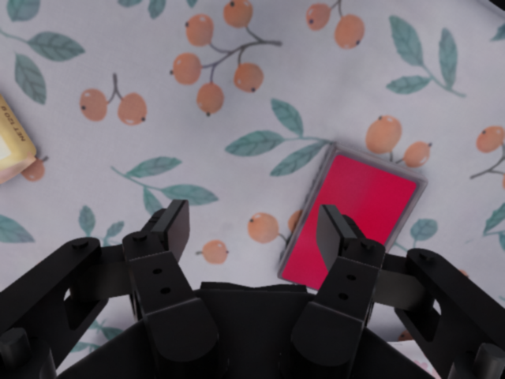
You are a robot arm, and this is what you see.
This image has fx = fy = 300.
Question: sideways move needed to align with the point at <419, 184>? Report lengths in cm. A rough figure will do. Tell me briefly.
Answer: Around 13 cm right.

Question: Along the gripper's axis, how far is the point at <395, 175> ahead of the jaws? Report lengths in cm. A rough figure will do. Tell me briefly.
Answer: Around 8 cm to go.

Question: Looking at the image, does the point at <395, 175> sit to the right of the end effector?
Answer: Yep

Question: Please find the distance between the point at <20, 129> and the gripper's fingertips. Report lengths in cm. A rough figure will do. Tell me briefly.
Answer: About 20 cm.

